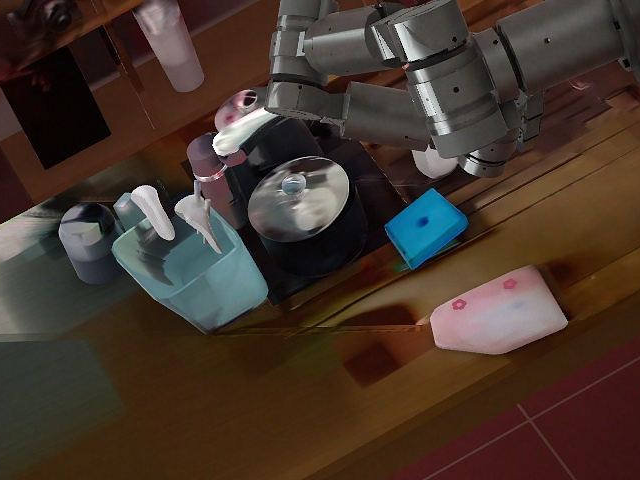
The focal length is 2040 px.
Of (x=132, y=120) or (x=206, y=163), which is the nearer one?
(x=206, y=163)

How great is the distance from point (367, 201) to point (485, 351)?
0.412 meters

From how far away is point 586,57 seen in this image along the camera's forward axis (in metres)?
2.294

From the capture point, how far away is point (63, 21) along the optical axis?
400.6 centimetres

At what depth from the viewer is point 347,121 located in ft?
8.305

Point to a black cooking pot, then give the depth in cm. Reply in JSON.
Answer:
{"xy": [317, 248], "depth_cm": 291.1}

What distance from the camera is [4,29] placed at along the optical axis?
13.462 feet

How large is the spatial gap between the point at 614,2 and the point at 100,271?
1.043m

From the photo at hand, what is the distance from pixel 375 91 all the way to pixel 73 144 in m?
1.820

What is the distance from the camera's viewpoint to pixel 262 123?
291.9 centimetres

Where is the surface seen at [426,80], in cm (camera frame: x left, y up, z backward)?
(-11.9, 17.9, -229.2)

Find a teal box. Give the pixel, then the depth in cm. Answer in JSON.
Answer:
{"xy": [189, 240], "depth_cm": 299.2}

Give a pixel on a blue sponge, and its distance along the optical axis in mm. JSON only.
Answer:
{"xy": [420, 241], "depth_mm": 2873}

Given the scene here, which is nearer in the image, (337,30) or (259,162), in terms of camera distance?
(337,30)

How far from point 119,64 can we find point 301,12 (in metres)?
1.897

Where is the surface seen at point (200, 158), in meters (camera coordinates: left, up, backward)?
(0.171, 0.117, -2.931)

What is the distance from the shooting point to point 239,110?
3.032 metres

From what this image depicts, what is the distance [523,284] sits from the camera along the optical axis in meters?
2.773

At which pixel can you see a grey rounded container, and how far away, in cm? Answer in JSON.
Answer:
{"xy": [89, 260], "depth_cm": 300.3}

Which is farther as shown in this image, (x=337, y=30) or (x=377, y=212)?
(x=377, y=212)

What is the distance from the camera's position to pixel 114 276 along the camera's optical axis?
303.1 centimetres
